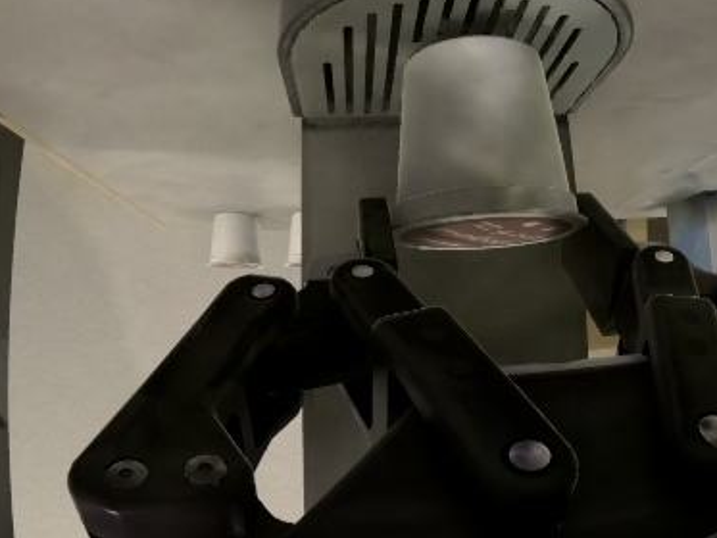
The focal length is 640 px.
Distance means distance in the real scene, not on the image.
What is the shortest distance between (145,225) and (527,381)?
2.356 feet

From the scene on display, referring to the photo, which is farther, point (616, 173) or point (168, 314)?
point (168, 314)

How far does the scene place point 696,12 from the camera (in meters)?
0.200

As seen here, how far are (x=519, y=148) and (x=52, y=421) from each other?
2.455 ft

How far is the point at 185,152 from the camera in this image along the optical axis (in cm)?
36.3

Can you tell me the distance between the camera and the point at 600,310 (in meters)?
0.139

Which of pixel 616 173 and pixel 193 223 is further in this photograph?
pixel 193 223

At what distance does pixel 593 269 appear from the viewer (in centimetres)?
14.3

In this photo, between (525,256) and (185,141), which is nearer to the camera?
(525,256)

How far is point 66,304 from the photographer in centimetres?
73.5

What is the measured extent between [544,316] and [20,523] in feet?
2.500

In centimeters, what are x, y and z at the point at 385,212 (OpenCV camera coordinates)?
(0.6, -1.3, 14.9)

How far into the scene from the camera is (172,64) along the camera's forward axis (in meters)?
0.242

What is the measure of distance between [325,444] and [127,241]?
0.603m

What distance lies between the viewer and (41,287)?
2.419 ft

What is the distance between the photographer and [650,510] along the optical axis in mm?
68

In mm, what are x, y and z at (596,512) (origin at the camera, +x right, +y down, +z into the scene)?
(28, 30, 69)
